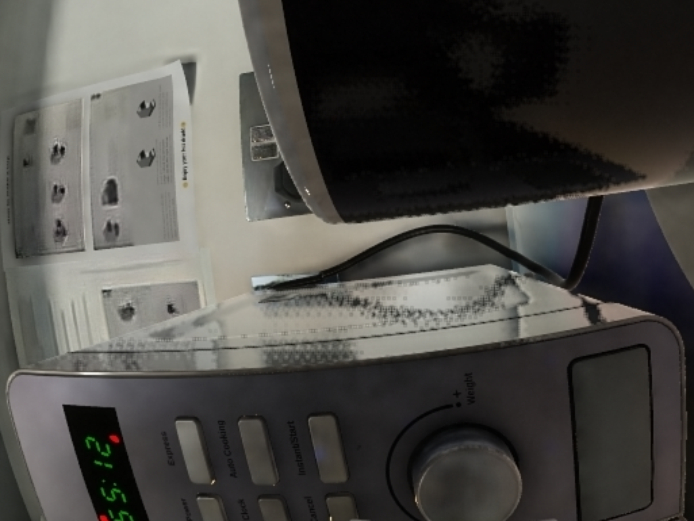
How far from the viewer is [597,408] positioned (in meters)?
0.127

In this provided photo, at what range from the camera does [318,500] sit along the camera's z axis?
0.461ft

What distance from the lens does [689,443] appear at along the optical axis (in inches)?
5.78

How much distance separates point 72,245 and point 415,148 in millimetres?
555

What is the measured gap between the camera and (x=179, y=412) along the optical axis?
5.69 inches

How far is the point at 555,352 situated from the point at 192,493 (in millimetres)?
123

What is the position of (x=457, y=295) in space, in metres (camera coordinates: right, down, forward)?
(0.059, 0.019, 0.260)

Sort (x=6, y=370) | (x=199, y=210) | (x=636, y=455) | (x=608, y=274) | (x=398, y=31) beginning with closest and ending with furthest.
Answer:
(x=398, y=31) → (x=636, y=455) → (x=608, y=274) → (x=199, y=210) → (x=6, y=370)

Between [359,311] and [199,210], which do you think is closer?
[359,311]

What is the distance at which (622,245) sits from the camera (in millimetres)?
195

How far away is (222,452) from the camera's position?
0.143 metres

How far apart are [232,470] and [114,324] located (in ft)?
1.341

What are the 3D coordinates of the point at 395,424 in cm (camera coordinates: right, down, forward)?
(1.2, 4.7, 13.6)

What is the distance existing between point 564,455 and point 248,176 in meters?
0.392

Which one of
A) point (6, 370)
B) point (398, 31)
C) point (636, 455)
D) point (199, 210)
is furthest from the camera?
point (6, 370)

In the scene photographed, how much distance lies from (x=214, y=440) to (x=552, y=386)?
10.3 cm

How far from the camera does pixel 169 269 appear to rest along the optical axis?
0.479m

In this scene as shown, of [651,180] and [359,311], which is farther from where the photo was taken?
[359,311]

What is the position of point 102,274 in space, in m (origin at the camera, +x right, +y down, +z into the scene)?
(-0.267, 0.021, 0.491)

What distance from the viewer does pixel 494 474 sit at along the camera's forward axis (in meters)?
0.119

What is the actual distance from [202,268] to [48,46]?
1.143ft

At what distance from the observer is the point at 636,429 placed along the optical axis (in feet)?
0.414
